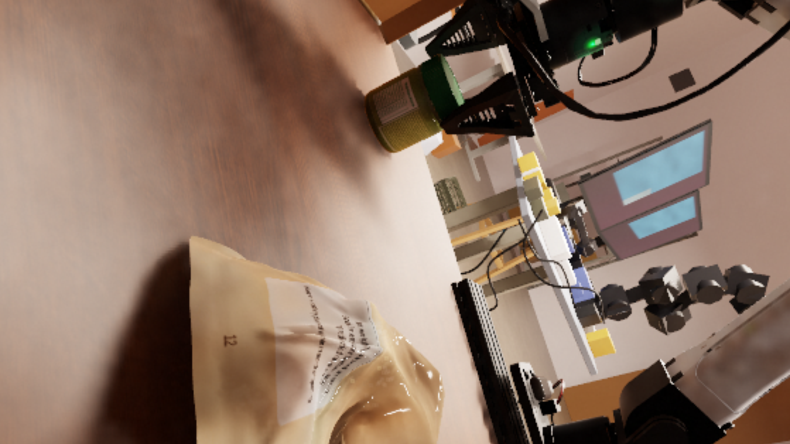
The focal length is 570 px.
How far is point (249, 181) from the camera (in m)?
0.315
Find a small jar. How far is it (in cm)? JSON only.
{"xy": [400, 106], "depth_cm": 53.6}
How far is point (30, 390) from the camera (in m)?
0.164
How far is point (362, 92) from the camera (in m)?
0.573
